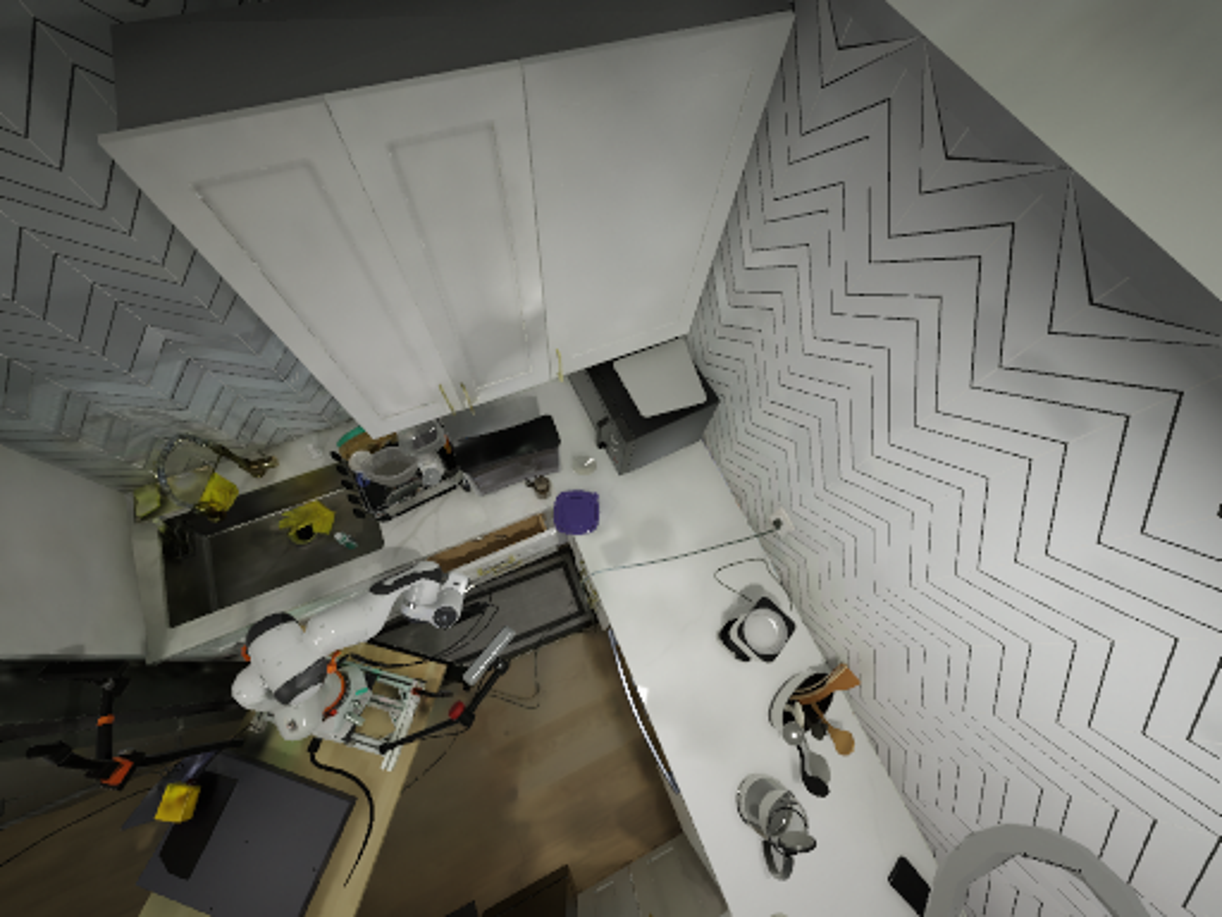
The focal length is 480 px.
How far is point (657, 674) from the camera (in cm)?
160.8
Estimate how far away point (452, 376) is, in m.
1.36
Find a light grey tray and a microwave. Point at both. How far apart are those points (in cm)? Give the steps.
Light grey tray: pixel (671, 388), depth ≈ 163.7 cm
Microwave: pixel (636, 445), depth ≈ 163.6 cm
Difference across the image ≈ 23.3 cm
Depth difference = 163.7 − 163.6 = 0.1 cm
Straight-line distance = √(difference across the image² + depth difference²) = √(23.3² + 0.1²) = 23.3 cm
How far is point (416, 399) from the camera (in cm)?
140.6
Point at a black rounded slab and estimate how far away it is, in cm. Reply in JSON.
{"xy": [912, 896], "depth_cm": 140.2}
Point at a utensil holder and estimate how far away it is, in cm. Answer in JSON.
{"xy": [803, 696], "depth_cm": 153.8}
